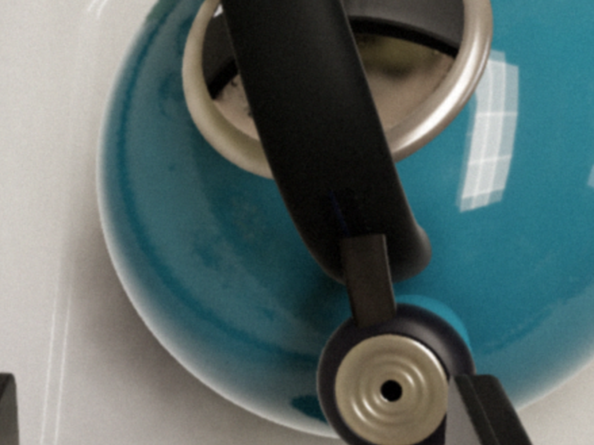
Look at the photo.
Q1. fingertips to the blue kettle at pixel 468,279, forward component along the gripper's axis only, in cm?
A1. Approximately 13.5 cm

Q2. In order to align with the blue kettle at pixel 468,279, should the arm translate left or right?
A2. Right

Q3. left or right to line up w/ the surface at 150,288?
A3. Left

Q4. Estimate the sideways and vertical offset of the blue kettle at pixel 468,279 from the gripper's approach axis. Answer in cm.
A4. 6.4 cm to the right, then 2.4 cm down

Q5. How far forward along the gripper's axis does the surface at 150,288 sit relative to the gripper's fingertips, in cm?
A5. Approximately 17.6 cm

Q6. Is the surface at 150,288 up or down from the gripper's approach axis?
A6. Down

